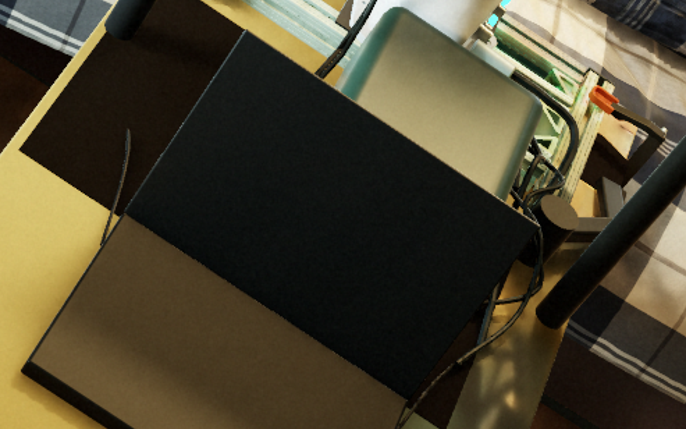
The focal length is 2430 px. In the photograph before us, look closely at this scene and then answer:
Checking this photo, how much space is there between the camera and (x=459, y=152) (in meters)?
2.548

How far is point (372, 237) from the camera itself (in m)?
2.361

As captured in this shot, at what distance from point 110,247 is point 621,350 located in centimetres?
98.8

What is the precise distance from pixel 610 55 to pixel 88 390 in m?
1.248

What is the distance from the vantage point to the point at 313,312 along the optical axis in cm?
239.9

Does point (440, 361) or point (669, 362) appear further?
point (669, 362)

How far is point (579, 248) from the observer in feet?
9.070

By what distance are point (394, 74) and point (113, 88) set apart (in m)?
0.299

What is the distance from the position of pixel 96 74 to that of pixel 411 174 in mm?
395

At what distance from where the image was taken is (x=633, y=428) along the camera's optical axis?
129.84 inches

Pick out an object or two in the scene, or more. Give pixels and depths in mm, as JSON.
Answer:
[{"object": "laptop", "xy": [400, 248], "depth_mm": 2361}]

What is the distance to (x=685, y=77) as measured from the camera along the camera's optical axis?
129.97 inches

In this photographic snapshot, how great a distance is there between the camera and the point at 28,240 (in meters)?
2.322

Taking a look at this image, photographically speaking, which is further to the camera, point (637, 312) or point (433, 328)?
point (637, 312)

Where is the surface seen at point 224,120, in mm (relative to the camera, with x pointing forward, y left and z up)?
(2340, 114, 90)

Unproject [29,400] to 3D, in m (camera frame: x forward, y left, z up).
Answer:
(2.186, 0.282, -0.167)

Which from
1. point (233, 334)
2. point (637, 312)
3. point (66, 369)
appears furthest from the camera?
point (637, 312)

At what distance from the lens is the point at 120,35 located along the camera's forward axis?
2.588 meters
